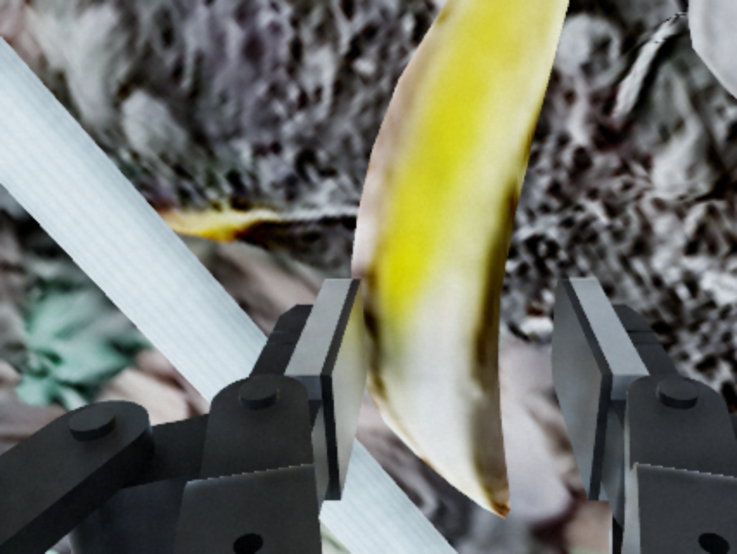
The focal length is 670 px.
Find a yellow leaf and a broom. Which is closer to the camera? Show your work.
Yellow leaf: pixel (447, 142), depth ≈ 11.1 cm
Broom: pixel (44, 167), depth ≈ 17.0 cm
Depths: 11.1 < 17.0
Answer: yellow leaf
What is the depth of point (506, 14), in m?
0.11
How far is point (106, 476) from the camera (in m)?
0.07
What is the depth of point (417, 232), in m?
0.12
